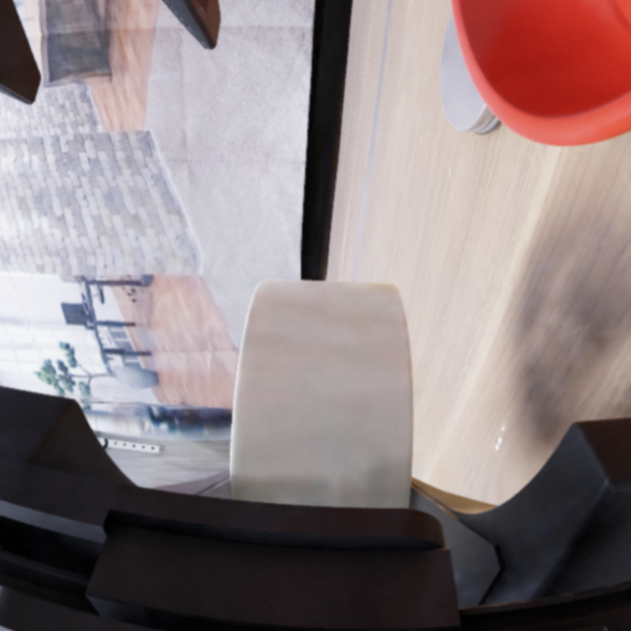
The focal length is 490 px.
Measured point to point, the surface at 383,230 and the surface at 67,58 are 57 centimetres apart.
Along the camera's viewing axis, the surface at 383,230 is 50 centimetres out.
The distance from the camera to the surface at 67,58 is 63 centimetres.
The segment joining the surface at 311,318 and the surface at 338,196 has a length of 69 centimetres.
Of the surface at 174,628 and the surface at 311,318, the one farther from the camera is the surface at 311,318.
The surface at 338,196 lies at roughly 81 centimetres from the camera.
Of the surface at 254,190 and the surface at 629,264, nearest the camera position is the surface at 629,264.
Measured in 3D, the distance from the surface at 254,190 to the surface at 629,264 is 72 centimetres.
